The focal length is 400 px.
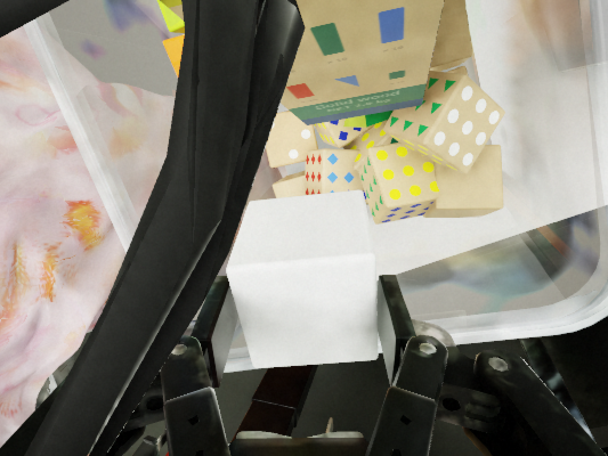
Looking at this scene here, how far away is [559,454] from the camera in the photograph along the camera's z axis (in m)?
0.085

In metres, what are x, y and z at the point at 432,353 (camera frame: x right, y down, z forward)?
(0.037, 0.036, 0.112)

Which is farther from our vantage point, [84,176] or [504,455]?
[84,176]

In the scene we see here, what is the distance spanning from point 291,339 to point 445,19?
0.283 metres

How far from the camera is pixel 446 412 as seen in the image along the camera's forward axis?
115mm

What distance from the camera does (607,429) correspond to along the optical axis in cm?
120.7

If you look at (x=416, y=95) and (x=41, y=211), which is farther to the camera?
(x=41, y=211)

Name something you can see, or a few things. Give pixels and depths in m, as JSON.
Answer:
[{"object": "white puzzle cube", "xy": [330, 302], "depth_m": 0.149}]

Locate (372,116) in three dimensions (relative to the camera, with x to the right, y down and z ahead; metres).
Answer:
(0.060, -0.097, 0.346)

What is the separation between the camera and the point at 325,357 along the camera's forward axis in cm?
16.6

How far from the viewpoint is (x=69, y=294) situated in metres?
0.308

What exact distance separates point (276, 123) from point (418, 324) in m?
0.332

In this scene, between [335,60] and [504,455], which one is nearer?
[504,455]

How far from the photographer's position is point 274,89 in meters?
0.030

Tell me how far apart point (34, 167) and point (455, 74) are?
0.306 metres

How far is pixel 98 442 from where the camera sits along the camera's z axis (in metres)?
0.023

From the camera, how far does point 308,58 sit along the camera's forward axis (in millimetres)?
175

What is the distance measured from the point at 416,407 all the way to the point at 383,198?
24.8 centimetres
